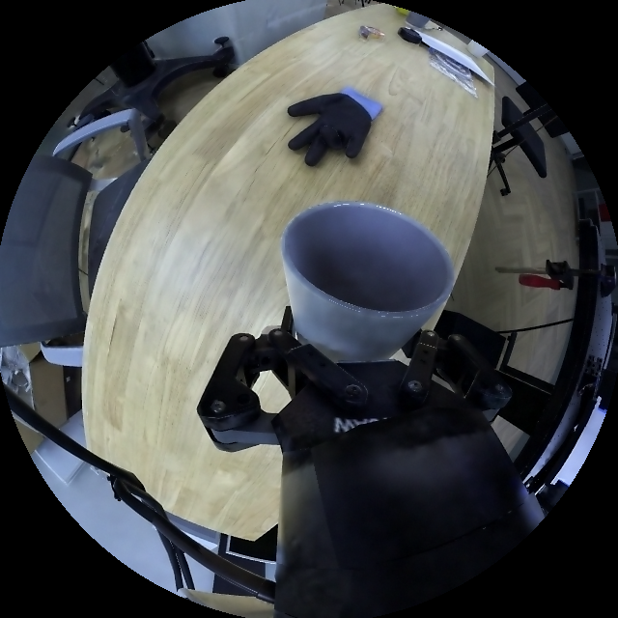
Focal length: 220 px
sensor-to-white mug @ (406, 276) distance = 132mm
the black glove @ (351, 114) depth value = 224mm
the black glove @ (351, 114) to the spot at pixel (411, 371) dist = 343mm
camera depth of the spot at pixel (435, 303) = 74mm
